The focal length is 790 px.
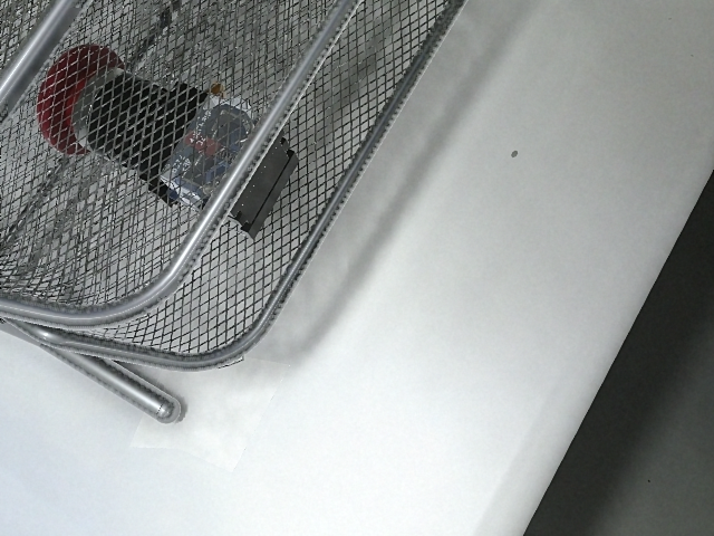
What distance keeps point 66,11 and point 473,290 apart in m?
0.17

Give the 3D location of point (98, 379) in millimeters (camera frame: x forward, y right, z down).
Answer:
(282, -93, 40)

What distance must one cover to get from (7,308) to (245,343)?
8.0 centimetres

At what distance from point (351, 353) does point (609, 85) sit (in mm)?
135

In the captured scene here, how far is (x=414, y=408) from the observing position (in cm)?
26.7

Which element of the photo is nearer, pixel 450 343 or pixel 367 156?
pixel 367 156

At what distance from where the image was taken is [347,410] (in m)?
0.27

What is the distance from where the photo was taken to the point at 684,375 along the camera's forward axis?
0.99 metres

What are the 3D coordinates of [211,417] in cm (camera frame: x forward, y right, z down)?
(28.2, -5.2, 5.3)

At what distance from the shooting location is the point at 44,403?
0.30 meters

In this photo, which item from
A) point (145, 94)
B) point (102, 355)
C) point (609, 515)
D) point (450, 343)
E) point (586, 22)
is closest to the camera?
point (102, 355)

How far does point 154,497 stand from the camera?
10.93 inches

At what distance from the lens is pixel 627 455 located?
3.211 feet

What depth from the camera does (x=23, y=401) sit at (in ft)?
0.99

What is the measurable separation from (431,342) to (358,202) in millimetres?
61

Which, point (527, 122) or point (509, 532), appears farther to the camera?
point (527, 122)

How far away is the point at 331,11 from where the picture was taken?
0.649ft

